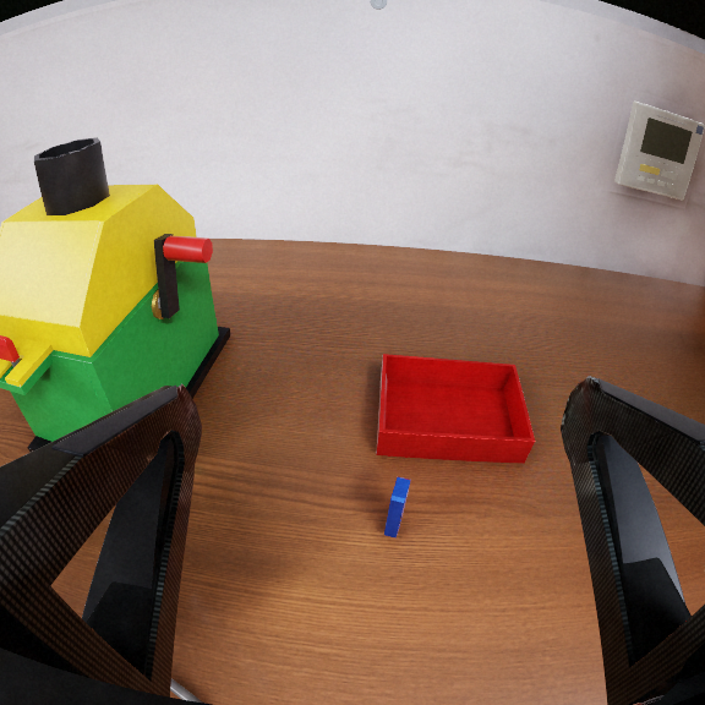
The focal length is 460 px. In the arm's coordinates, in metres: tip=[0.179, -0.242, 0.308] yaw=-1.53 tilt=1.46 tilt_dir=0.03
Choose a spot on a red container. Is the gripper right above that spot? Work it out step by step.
Red container: pixel (447, 410)
Spot straight below the gripper: (354, 643)
Gap right in the image ≈ 0.079 m
Gap up in the image ≈ 0.194 m
Image right, in the arm's axes = (cos(yaw), sin(yaw)) = (cos(-1.53), sin(-1.53)) = (0.041, -0.999)
Image up, in the arm's axes = (-sin(yaw), cos(yaw)) = (0.999, 0.041)
Move = gap right × image right + gap up × image up = 0.079 × (0.041, -0.999) + 0.194 × (0.999, 0.041) = (0.197, -0.071) m
Goal = tip + move = (0.179, -0.242) + (0.197, -0.071) = (0.376, -0.313) m
Distance to move = √(0.197² + (-0.071)²) = 0.209 m
Lined up (within 0.02 m)? 0.209 ≥ 0.02, so no
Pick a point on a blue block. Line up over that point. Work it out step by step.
Blue block: pixel (393, 520)
Spot straight below the gripper: (354, 643)
Gap right in the image ≈ 0.023 m
Gap up in the image ≈ 0.073 m
Image right, in the arm's axes = (cos(yaw), sin(yaw)) = (cos(-1.53), sin(-1.53)) = (0.041, -0.999)
Image up, in the arm's axes = (-sin(yaw), cos(yaw)) = (0.999, 0.041)
Move = gap right × image right + gap up × image up = 0.023 × (0.041, -0.999) + 0.073 × (0.999, 0.041) = (0.074, -0.020) m
Goal = tip + move = (0.179, -0.242) + (0.074, -0.020) = (0.253, -0.262) m
Distance to move = √(0.074² + (-0.020)²) = 0.077 m
Lined up before the move (within 0.02 m)? 0.077 ≥ 0.02, so no
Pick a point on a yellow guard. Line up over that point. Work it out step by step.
Yellow guard: pixel (44, 301)
Spot straight below the gripper: (354, 643)
Gap right in the image ≈ -0.200 m
Gap up in the image ≈ 0.134 m
Image right, in the arm's axes = (cos(yaw), sin(yaw)) = (cos(-1.53), sin(-1.53)) = (0.041, -0.999)
Image up, in the arm's axes = (-sin(yaw), cos(yaw)) = (0.999, 0.041)
Move = gap right × image right + gap up × image up = -0.200 × (0.041, -0.999) + 0.134 × (0.999, 0.041) = (0.126, 0.205) m
Goal = tip + move = (0.179, -0.242) + (0.126, 0.205) = (0.305, -0.037) m
Distance to move = √(0.126² + 0.205²) = 0.241 m
Lined up before the move (within 0.02 m)? 0.241 ≥ 0.02, so no
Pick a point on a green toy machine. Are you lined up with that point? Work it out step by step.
Green toy machine: pixel (186, 349)
Spot straight below the gripper: (354, 643)
Gap right in the image ≈ -0.145 m
Gap up in the image ≈ 0.219 m
Image right, in the arm's axes = (cos(yaw), sin(yaw)) = (cos(-1.53), sin(-1.53)) = (0.041, -0.999)
Image up, in the arm's axes = (-sin(yaw), cos(yaw)) = (0.999, 0.041)
Move = gap right × image right + gap up × image up = -0.145 × (0.041, -0.999) + 0.219 × (0.999, 0.041) = (0.213, 0.154) m
Goal = tip + move = (0.179, -0.242) + (0.213, 0.154) = (0.392, -0.088) m
Distance to move = √(0.213² + 0.154²) = 0.263 m
Lined up (within 0.02 m)? 0.263 ≥ 0.02, so no
